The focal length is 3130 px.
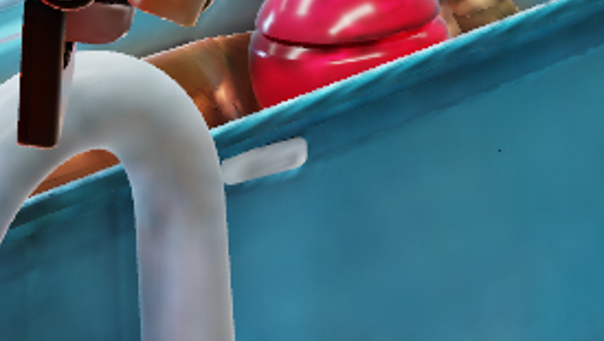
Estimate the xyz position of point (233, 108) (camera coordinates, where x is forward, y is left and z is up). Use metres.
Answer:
(0.790, 0.017, 0.016)

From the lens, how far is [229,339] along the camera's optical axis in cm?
68.6

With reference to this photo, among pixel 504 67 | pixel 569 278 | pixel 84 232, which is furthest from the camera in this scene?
pixel 569 278

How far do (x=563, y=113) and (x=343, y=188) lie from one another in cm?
7.0

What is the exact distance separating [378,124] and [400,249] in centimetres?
3.9

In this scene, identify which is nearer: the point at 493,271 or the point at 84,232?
the point at 84,232

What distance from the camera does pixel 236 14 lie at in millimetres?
815

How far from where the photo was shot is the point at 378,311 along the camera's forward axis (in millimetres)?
770

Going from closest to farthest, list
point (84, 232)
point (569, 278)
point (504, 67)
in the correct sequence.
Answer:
point (84, 232)
point (504, 67)
point (569, 278)

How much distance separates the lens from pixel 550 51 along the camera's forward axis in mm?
769

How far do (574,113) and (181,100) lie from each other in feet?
0.539

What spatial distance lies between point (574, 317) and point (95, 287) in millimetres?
163

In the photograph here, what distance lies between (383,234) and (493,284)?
46 millimetres

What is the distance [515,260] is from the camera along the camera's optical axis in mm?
795

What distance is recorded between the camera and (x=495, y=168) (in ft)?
2.542

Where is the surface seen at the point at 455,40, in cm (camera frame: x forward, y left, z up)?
(73.9, -3.6, 3.1)

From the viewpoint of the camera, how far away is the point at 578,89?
0.782m

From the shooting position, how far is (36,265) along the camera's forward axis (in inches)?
27.28

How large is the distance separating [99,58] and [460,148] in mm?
154

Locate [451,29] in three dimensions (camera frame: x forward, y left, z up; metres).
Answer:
(0.819, -0.039, 0.037)

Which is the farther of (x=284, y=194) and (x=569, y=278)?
(x=569, y=278)

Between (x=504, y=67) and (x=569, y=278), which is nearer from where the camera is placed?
(x=504, y=67)

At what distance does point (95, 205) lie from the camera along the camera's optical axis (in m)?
0.694
